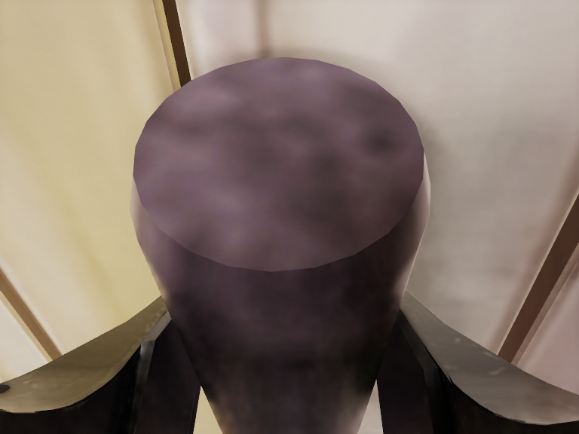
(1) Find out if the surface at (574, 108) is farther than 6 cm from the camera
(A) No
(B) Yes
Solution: B
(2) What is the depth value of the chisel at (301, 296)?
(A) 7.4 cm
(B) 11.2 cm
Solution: A
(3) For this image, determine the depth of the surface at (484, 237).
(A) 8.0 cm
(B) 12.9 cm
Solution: B
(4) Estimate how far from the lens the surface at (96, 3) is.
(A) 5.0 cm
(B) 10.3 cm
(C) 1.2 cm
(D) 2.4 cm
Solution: B
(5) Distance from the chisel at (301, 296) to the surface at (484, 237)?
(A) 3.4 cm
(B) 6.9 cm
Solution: B
